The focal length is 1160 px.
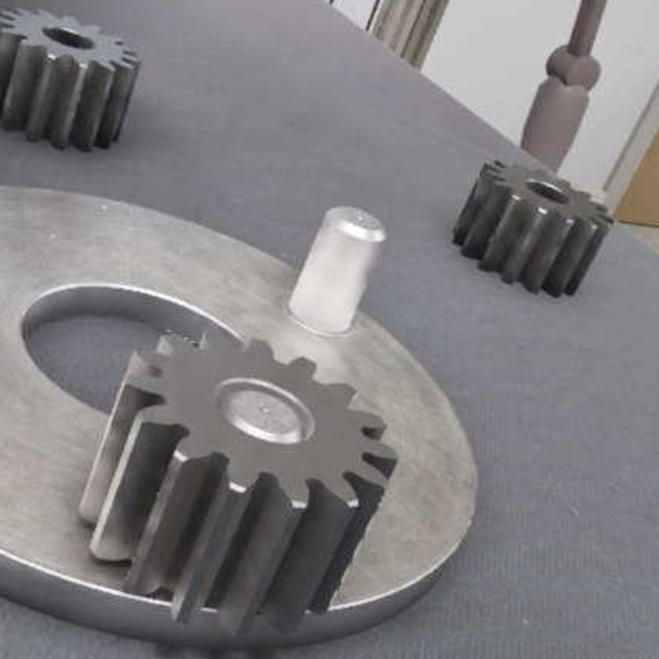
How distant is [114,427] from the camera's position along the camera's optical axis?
0.166m

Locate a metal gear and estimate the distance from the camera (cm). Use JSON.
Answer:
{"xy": [25, 88], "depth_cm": 30.9}

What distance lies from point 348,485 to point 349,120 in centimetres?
29.6

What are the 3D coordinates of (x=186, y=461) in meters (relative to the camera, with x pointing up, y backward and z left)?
(-0.018, -0.153, 0.019)

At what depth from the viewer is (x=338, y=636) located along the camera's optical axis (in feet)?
0.612

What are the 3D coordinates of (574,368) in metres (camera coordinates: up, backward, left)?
(-0.010, -0.316, -0.064)

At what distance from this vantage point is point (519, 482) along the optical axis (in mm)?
253

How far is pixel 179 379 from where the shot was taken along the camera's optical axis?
169 millimetres

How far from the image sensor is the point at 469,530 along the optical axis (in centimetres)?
22.9

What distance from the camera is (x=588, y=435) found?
0.933 feet

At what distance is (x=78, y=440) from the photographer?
19.2 cm

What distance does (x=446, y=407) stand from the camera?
251 mm

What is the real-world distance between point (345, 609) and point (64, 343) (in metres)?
0.085
